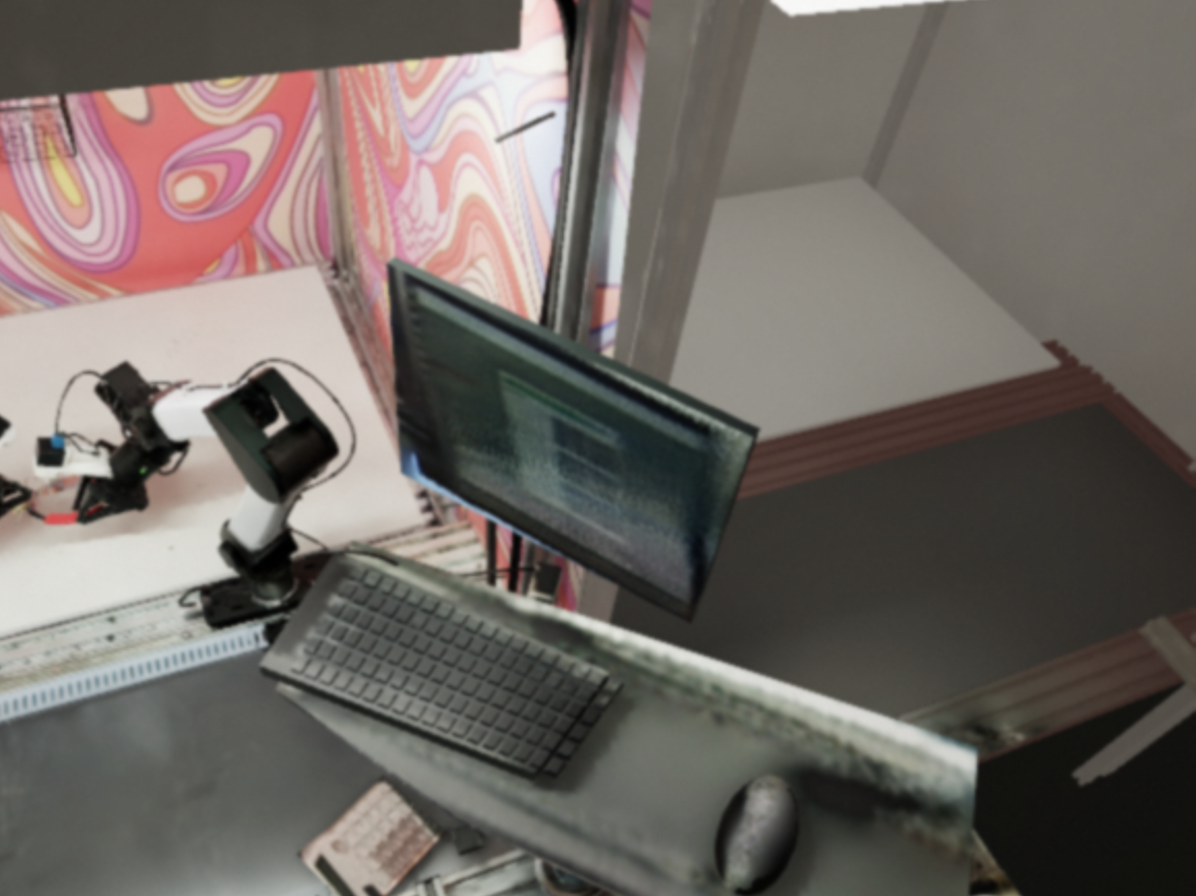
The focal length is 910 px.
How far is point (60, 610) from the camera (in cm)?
127.7
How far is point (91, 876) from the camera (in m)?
1.059
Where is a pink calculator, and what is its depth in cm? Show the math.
Location: (379, 843)
Endpoints: (330, 888), (416, 803)
Span in pixels = sqrt((416 - 330)^2 + (888 - 803)^2) = 121 px
True span: about 14.0 cm
Depth = focal length * true span / span in pixels = 910 * 14.0 / 121 = 105.3 cm
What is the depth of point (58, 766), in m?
1.139
